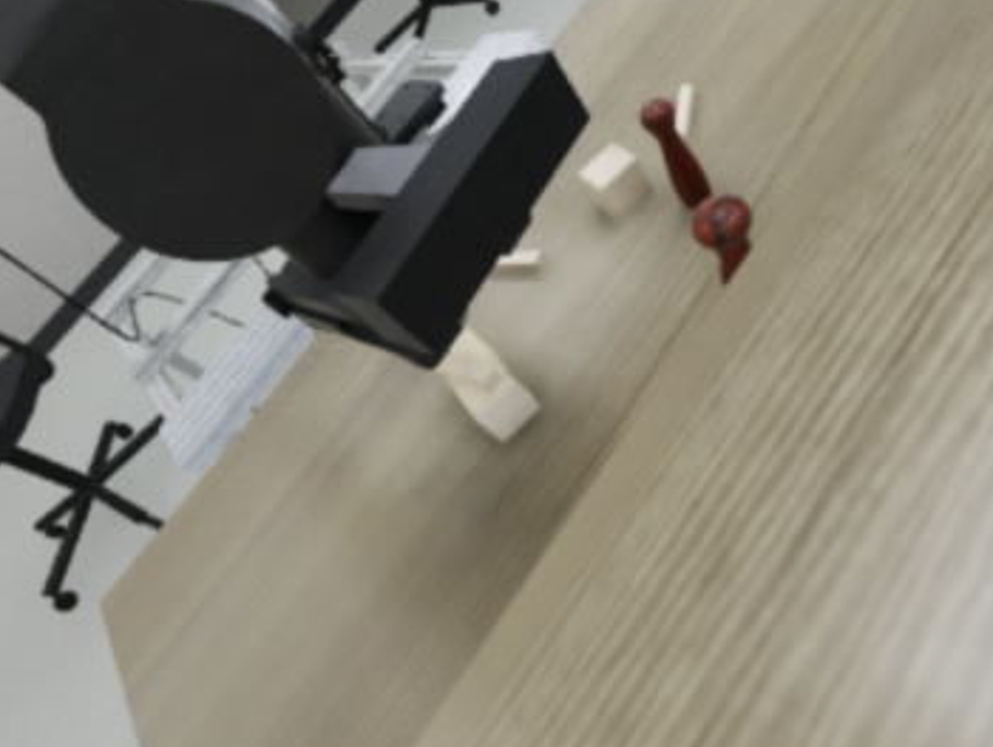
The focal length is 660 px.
the light wooden cube at (x=614, y=166) grasp width (cm) = 3.4
